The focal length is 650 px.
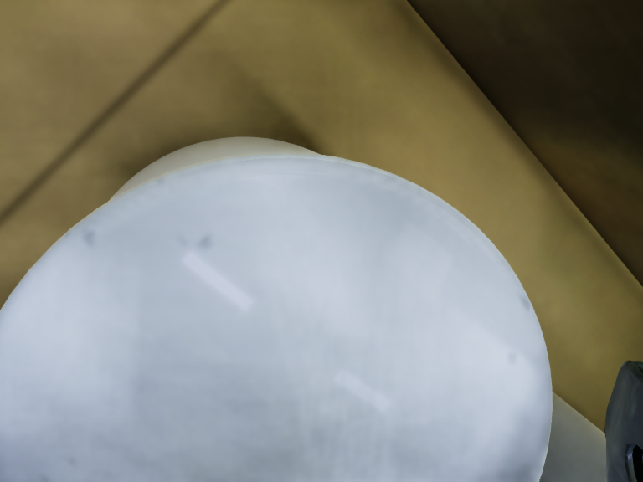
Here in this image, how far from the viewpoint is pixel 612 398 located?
0.101 m

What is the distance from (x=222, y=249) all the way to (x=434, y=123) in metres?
0.105

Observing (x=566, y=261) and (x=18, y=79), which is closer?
(x=18, y=79)

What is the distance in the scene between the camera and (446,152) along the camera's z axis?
181 mm

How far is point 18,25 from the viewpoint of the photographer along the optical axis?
15.4cm

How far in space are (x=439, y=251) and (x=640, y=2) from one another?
4.7 cm

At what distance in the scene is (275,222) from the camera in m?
0.090

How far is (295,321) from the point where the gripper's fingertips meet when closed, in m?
0.015

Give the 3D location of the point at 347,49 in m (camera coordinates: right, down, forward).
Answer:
(0.007, -0.050, 0.169)

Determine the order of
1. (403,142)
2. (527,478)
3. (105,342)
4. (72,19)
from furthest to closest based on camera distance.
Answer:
(403,142) > (72,19) > (527,478) > (105,342)

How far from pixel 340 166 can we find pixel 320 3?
0.289 ft

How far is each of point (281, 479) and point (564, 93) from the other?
99 millimetres

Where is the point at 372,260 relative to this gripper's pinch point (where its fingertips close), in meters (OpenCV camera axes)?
(0.011, -0.021, -0.006)

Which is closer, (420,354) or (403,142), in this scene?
(420,354)

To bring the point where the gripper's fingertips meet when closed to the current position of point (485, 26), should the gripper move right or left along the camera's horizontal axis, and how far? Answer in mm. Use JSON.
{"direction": "right", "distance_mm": 40}

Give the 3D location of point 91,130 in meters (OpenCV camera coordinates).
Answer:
(-0.057, -0.027, 0.162)

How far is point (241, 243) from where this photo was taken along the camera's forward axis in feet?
0.292

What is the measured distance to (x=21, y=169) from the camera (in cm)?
16.1

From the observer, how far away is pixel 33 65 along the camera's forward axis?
156mm

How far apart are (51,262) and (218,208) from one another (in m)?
0.023

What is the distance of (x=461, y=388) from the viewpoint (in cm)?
9.9

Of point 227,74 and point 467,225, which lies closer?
point 467,225

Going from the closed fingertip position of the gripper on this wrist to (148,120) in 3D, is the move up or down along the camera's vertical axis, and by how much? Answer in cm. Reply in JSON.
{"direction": "up", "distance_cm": 5.4}

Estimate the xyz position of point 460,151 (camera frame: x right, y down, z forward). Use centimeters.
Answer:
(3.9, -2.5, 18.1)

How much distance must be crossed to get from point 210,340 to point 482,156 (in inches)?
4.65

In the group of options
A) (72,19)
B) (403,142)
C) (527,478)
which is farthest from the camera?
(403,142)

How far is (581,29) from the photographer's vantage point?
0.372 feet
